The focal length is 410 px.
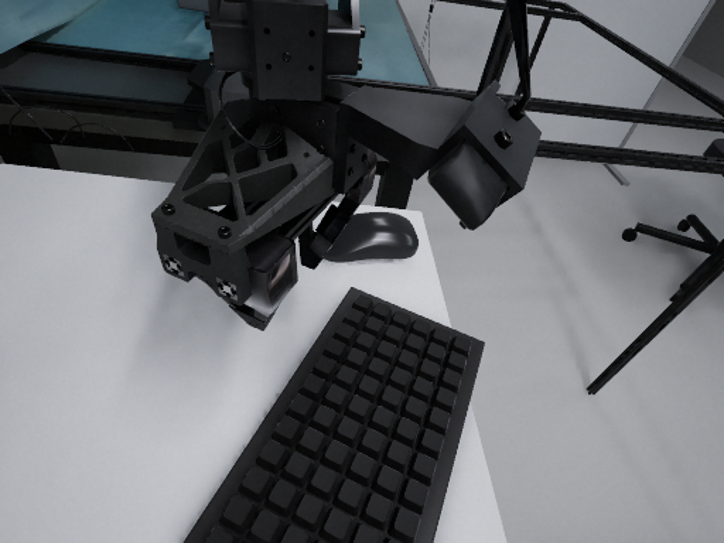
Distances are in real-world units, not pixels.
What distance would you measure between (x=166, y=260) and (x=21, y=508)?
0.193m

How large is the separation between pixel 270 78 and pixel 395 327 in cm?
24.5

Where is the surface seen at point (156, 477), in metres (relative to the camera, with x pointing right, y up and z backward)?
(-0.135, -0.135, -0.270)

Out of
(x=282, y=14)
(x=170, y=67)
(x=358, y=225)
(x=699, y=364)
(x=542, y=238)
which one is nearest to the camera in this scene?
(x=282, y=14)

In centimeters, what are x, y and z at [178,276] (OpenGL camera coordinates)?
(-8.7, -0.2, -19.6)

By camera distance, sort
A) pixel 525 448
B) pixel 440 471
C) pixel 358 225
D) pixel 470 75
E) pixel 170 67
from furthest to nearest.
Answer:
pixel 470 75 → pixel 525 448 → pixel 170 67 → pixel 358 225 → pixel 440 471

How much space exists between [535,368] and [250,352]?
114.3cm

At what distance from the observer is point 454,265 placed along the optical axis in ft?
5.137

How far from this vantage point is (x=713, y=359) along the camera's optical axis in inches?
55.26

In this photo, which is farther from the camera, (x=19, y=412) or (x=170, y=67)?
(x=170, y=67)

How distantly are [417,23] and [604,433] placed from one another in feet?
5.610

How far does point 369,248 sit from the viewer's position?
429 millimetres

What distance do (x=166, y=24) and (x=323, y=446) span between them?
36.24 inches

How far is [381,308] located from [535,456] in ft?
3.066

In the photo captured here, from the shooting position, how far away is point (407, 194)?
73.3cm

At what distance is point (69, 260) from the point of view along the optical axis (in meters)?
0.390

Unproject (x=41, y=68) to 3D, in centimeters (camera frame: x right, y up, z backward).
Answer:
(-49.1, 31.1, -63.4)

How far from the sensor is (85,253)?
39.8cm

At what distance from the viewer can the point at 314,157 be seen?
0.627 ft

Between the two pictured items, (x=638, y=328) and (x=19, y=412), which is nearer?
(x=19, y=412)

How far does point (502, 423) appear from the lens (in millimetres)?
1126

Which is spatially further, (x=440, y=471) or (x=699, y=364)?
(x=699, y=364)

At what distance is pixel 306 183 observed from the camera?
0.186 m
